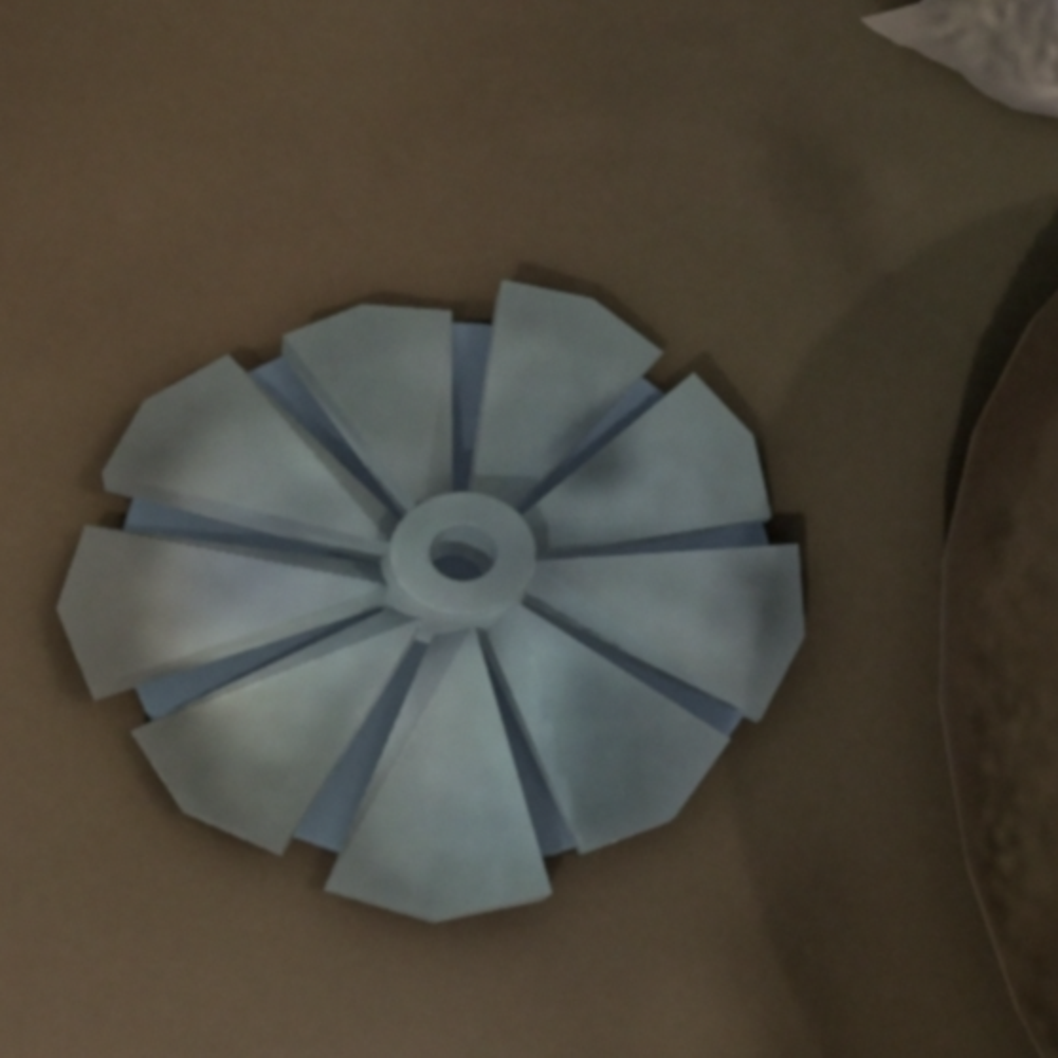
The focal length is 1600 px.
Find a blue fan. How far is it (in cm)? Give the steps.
Location: (554, 651)
Edge pixels: (155, 768), (727, 409)
Apparent size = √((727 − 155)² + (768 − 409)²) = 675 px
Actual size ≈ 10.6 cm
Depth = focal length × actual size ÷ apparent size = 1600 × 10.6 ÷ 675 = 25.1 cm
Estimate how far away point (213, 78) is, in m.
0.28
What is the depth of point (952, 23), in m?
0.29
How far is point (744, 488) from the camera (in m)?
0.26
